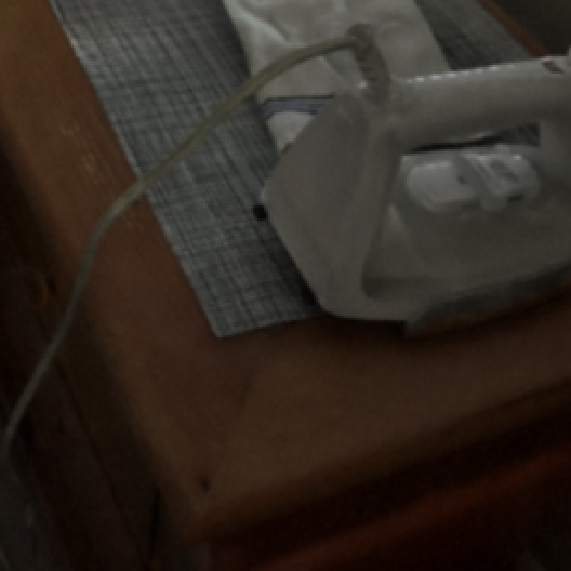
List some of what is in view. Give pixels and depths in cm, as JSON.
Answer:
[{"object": "iron power cord", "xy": [128, 197], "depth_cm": 43.9}, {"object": "white iron", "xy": [533, 228], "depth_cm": 51.1}]

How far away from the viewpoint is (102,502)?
790mm

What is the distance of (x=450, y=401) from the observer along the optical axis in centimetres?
48.1

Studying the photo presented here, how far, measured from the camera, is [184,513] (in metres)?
0.42

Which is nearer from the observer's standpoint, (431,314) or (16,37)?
(431,314)

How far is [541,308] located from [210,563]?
245mm

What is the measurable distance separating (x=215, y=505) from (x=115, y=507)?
13.74 inches

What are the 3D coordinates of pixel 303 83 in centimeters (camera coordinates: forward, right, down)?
(63.6, 1.2, -13.8)

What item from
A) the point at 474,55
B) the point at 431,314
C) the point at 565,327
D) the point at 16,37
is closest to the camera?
the point at 431,314

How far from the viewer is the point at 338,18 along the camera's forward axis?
70.4cm

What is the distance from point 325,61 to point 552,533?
0.61 metres

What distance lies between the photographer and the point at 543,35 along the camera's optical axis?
0.85 m

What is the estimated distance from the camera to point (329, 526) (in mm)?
592

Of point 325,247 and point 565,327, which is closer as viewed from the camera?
point 325,247

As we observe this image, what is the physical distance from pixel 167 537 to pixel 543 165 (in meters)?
0.34

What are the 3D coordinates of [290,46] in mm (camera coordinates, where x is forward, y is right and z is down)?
(654, 3, -168)

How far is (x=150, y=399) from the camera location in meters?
0.45

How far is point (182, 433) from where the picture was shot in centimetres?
44.1
